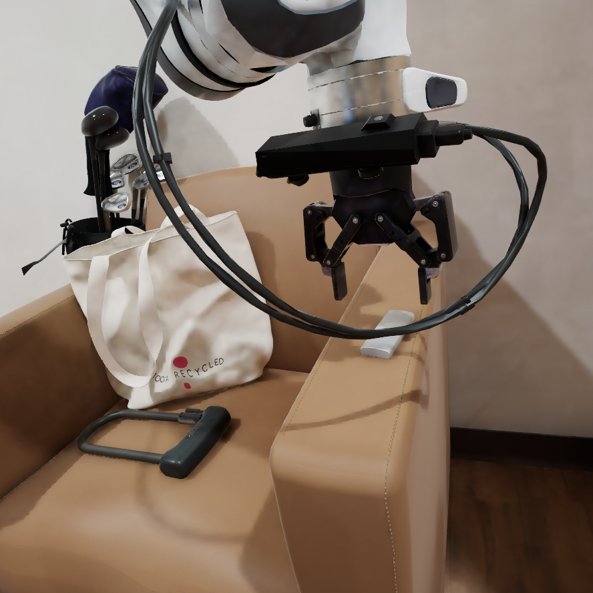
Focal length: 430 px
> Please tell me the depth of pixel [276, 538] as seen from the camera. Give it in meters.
approximately 0.521 metres
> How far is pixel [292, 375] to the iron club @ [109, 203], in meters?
approximately 0.592 metres
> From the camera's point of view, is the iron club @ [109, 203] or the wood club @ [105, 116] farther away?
the iron club
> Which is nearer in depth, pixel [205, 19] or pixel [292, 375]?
pixel [205, 19]
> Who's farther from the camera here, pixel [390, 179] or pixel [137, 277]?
pixel [137, 277]
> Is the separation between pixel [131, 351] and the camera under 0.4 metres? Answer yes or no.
no
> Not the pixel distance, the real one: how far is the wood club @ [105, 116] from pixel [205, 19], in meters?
approximately 0.689 metres
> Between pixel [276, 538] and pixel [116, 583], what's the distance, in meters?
approximately 0.221 metres
